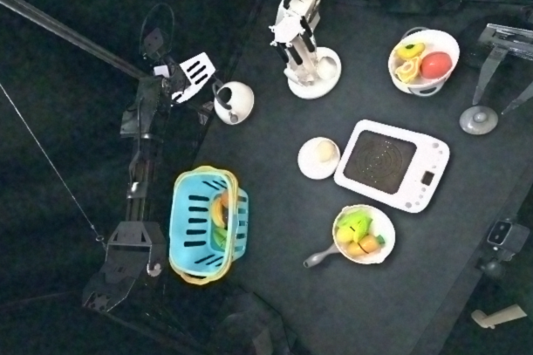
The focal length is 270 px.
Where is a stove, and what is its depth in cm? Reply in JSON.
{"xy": [414, 168], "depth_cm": 52.2}
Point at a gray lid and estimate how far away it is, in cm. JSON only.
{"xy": [470, 119], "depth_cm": 50.7}
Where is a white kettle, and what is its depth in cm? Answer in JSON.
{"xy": [232, 100], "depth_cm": 73.6}
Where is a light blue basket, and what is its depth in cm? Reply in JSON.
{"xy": [183, 190], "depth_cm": 71.4}
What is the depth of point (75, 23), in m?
0.504
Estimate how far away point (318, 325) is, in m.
0.590
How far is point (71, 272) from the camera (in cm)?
70.1
